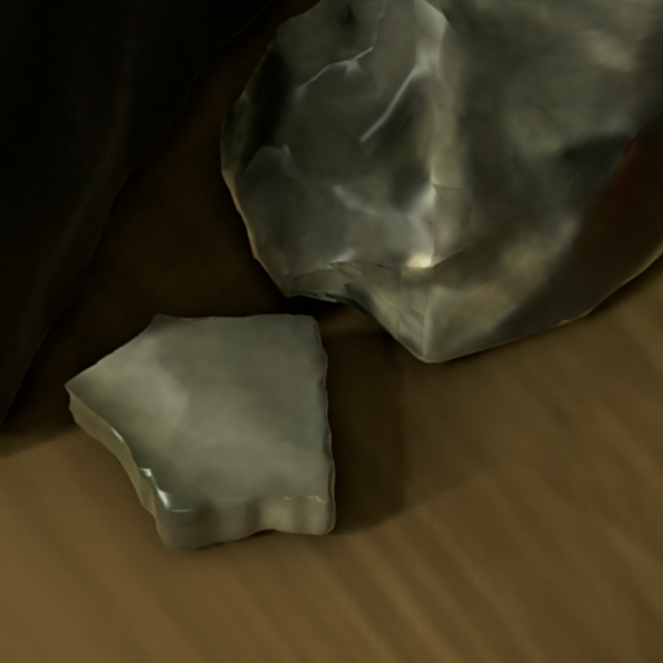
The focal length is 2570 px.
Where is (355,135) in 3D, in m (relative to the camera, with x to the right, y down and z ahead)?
(0.004, -0.030, 0.394)

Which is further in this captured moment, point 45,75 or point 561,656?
point 561,656

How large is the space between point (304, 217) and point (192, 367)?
0.097ft

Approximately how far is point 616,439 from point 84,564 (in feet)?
0.277

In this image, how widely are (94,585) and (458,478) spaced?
0.058 metres

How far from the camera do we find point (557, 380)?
1.327ft

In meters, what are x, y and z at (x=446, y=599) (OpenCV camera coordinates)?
(0.017, 0.040, 0.385)

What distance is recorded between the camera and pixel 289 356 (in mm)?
389

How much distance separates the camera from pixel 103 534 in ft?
1.280

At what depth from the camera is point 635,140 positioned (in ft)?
1.304

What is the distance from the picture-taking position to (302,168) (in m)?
0.393

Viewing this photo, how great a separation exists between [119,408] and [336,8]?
71 mm

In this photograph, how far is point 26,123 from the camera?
354 millimetres

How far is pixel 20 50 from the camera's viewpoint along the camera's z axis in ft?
1.163

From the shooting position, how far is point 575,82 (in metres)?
0.396

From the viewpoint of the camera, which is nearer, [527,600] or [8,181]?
[8,181]

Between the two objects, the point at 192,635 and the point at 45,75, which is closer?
the point at 45,75
